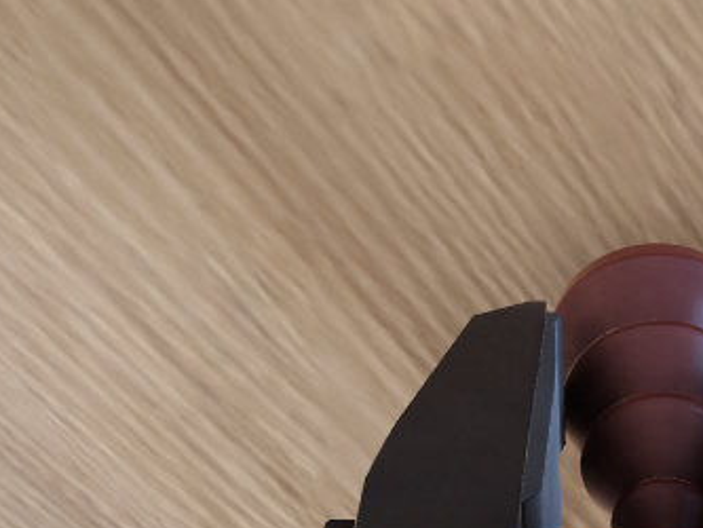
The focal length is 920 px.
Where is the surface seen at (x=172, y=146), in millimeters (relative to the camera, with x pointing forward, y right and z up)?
(176, -29, 21)

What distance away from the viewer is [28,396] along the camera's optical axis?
0.705 feet

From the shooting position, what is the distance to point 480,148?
16.0 cm

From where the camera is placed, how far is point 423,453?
0.320ft

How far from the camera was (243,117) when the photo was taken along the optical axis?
0.169 m

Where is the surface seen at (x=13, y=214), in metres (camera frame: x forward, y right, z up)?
(0.192, -0.057, 0.011)

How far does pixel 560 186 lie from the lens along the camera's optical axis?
0.160 metres

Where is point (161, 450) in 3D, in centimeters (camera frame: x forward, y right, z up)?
(21.5, -3.5, -3.7)

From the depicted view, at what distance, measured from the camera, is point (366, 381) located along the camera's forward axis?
0.193 metres

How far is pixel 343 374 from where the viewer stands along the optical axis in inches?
7.62

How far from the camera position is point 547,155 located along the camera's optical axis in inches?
6.21

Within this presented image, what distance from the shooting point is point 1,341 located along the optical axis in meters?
0.209
